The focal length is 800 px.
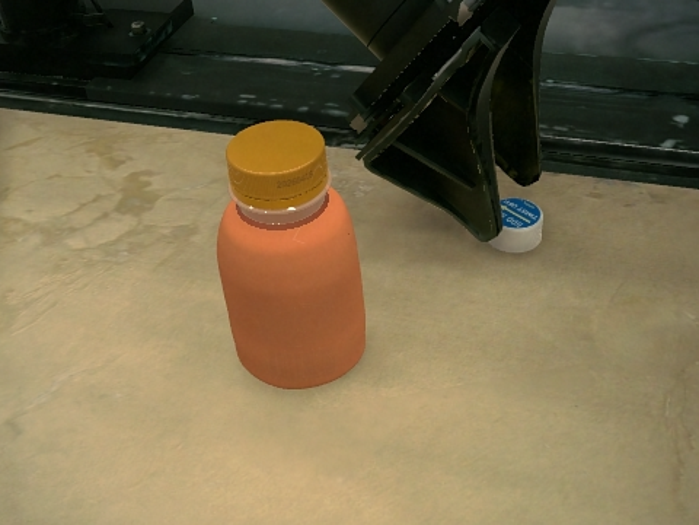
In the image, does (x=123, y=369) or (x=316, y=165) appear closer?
(x=316, y=165)

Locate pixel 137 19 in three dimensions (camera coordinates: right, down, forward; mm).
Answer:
(-168, -192, 624)

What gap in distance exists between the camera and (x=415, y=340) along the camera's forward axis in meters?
0.388

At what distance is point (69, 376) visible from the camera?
0.380 metres

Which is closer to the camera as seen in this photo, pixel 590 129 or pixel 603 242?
pixel 603 242

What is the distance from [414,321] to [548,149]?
0.186 metres

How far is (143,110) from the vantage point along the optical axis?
1.961 feet

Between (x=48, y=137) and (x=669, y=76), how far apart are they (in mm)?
430

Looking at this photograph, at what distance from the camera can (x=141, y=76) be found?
60.6 cm

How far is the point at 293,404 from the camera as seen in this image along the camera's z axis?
36.1 centimetres

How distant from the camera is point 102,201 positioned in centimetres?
48.7

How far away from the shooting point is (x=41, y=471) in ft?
1.113

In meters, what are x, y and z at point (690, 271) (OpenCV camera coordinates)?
(0.173, 0.005, 0.415)

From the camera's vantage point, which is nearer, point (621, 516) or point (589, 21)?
point (621, 516)

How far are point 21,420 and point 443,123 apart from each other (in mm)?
241

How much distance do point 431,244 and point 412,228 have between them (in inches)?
0.69

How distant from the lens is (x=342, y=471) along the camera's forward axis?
33.4 centimetres

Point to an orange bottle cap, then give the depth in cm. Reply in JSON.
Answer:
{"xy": [251, 158], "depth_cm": 30.5}
